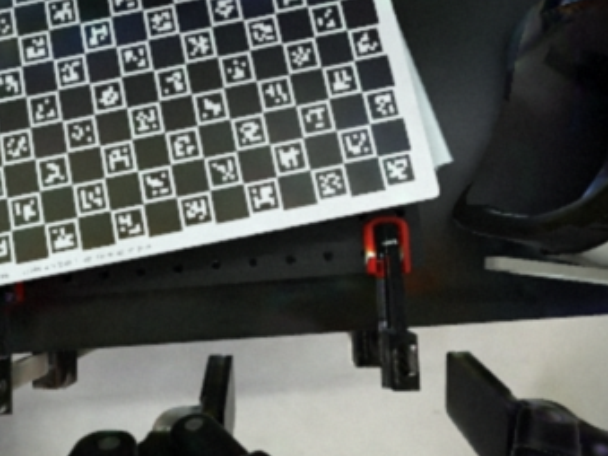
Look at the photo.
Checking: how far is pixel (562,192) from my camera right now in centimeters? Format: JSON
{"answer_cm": 33.7}
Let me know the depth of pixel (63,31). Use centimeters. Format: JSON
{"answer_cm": 26.4}
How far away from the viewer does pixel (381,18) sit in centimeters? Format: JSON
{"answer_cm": 28.5}
